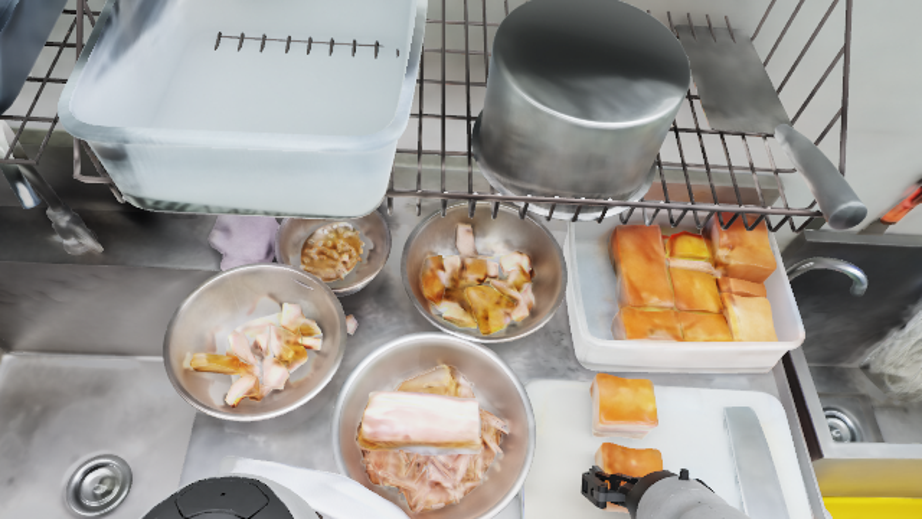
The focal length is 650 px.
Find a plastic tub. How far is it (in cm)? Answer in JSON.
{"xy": [186, 97], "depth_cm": 65.8}
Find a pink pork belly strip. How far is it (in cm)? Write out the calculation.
Pixel: (424, 420)
Opposite edges: (361, 418), (480, 428)
Apparent size = sqrt((480 - 361)^2 + (428 - 418)^2) = 119 px
True size ≈ 15.5 cm
Distance from the camera = focal length * true size / apparent size = 650 * 15.5 / 119 = 84.7 cm
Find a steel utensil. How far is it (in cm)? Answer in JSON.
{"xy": [725, 104], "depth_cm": 70.6}
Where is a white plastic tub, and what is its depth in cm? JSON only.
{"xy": [594, 293], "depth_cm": 107.8}
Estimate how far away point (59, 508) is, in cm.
115.2
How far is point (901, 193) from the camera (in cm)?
110.3
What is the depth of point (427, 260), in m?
1.04
